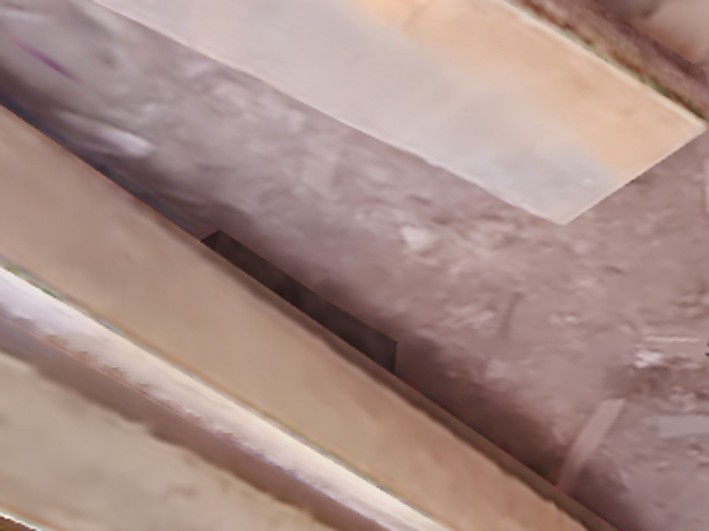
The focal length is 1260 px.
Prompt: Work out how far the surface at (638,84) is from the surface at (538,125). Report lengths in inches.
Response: 1.2

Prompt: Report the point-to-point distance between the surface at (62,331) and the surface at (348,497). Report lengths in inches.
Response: 5.4

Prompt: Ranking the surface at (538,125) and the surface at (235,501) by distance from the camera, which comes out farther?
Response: surface at (235,501)

